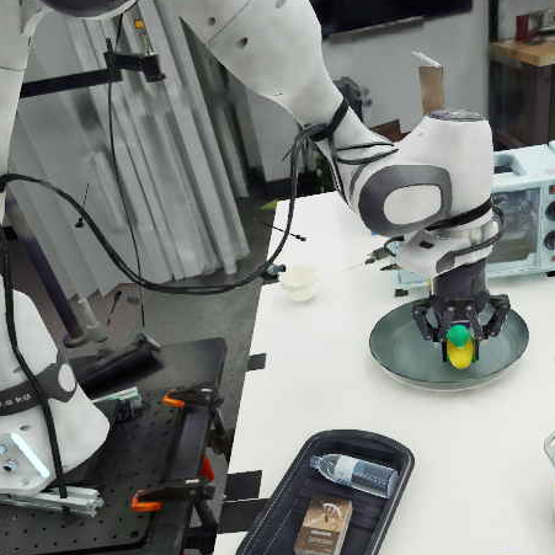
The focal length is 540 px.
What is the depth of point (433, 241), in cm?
69.1
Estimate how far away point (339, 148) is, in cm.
68.3
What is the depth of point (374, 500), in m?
0.672
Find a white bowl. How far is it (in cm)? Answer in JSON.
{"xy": [300, 276], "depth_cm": 115.6}
